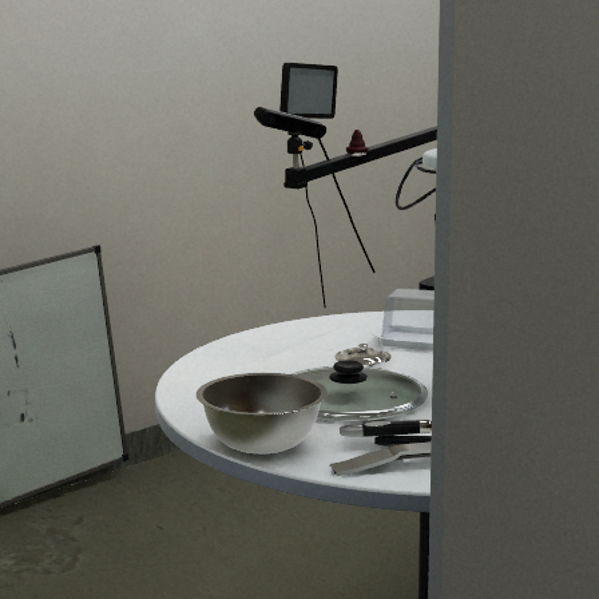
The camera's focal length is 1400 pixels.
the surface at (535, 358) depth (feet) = 4.0
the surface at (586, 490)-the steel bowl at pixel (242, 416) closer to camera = surface at (586, 490)
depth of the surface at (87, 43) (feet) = 11.8
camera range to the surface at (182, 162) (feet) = 12.8
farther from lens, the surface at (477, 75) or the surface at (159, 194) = surface at (159, 194)
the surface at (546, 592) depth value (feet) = 4.1
